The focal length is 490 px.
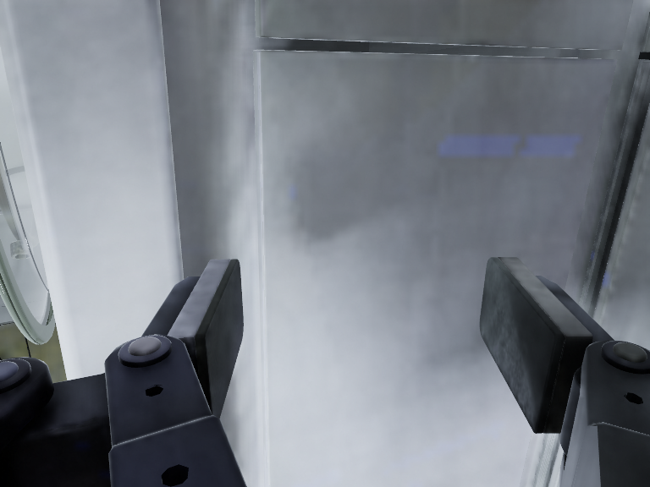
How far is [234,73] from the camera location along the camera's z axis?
0.510 feet

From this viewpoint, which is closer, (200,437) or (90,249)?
(200,437)

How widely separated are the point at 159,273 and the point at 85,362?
3.3cm

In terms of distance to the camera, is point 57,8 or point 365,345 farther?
point 365,345

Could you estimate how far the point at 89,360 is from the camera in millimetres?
142

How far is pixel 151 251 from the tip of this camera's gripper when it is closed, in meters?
0.06

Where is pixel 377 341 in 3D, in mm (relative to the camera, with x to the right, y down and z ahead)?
(21, 39, 195)

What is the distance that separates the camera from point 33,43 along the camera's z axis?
0.364ft

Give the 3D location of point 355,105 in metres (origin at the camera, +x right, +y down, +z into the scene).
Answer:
(0.009, -0.044, 0.156)

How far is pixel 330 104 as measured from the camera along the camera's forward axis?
0.15m

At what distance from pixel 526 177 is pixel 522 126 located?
0.072 feet

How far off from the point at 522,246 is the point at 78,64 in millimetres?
179

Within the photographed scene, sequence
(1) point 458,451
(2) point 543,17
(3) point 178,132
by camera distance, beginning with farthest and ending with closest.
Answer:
(1) point 458,451 > (2) point 543,17 > (3) point 178,132

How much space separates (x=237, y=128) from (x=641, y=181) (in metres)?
0.19

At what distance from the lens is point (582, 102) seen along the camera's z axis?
0.20 metres

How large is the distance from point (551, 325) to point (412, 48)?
0.451 ft

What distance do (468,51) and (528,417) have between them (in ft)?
0.52

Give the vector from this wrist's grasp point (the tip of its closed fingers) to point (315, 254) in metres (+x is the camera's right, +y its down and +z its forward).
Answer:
(-0.013, -0.007, 0.042)

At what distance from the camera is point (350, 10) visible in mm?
144

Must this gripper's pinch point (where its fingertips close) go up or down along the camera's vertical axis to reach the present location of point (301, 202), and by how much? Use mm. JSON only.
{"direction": "up", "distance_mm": 24}

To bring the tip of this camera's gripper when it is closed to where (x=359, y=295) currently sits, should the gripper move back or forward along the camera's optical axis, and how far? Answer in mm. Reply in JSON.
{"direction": "forward", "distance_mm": 57}

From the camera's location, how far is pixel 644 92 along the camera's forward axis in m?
0.23

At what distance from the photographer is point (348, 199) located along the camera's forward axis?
0.547 ft

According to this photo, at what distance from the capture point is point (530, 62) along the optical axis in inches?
7.09

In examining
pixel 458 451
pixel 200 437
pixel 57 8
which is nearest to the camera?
pixel 200 437

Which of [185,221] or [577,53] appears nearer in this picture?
[185,221]

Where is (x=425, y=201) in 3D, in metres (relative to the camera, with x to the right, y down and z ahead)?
(0.037, -0.015, 0.181)
